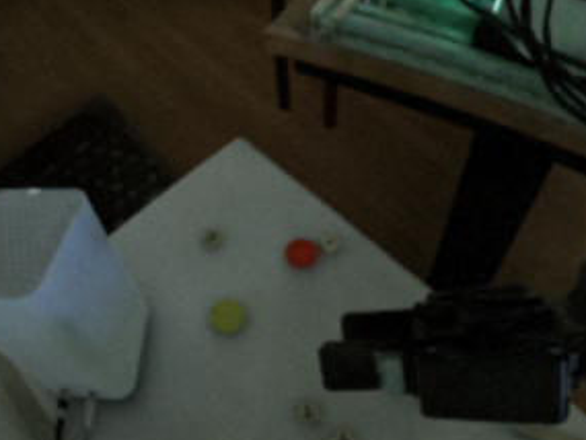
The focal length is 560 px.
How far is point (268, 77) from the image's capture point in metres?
1.641

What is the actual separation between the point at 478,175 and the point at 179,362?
408 millimetres

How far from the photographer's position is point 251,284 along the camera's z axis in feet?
1.797

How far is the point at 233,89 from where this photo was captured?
161.8cm

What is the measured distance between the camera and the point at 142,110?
62.79 inches

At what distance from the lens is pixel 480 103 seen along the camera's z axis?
1.789 feet

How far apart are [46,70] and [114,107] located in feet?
1.265

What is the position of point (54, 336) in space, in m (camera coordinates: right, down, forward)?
(-0.166, 0.075, 0.355)

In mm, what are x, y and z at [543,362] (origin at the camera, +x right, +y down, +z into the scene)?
(87, 50, 175)

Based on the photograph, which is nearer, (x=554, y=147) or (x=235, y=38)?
(x=554, y=147)

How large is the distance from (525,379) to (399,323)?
104 mm

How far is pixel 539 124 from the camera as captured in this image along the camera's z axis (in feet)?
1.724

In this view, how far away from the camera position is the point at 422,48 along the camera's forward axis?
21.14 inches

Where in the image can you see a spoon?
(556,438)

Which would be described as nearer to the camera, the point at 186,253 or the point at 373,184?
the point at 186,253

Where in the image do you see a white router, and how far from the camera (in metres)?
(48, 313), 0.334 metres

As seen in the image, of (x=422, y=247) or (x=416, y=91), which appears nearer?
(x=416, y=91)

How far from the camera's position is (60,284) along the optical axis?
13.40 inches

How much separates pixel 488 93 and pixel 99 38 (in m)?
1.641
